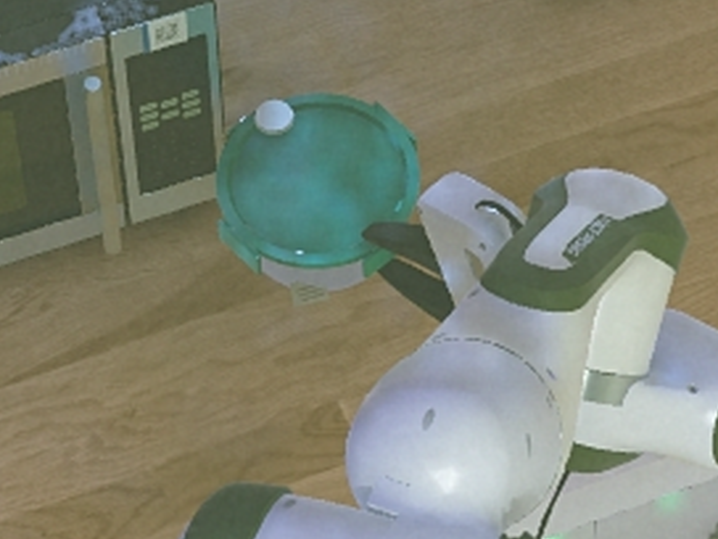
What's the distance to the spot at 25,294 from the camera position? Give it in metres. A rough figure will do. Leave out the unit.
2.7
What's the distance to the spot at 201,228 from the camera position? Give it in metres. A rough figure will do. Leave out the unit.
2.7
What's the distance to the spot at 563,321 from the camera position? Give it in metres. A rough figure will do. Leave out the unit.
2.1
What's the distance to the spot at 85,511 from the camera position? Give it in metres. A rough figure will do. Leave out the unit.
2.6
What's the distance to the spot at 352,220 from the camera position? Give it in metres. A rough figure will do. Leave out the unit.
2.5
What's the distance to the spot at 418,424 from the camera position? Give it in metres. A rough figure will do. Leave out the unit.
1.9
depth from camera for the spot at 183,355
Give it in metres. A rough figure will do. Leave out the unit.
2.6
